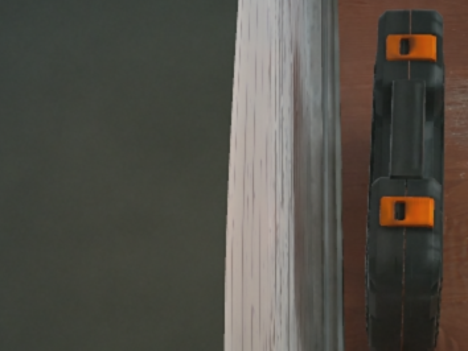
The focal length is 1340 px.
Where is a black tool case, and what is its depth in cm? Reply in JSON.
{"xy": [399, 133], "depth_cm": 148.6}
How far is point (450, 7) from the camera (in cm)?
192.3
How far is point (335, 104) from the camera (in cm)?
188.2
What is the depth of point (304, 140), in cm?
180.2
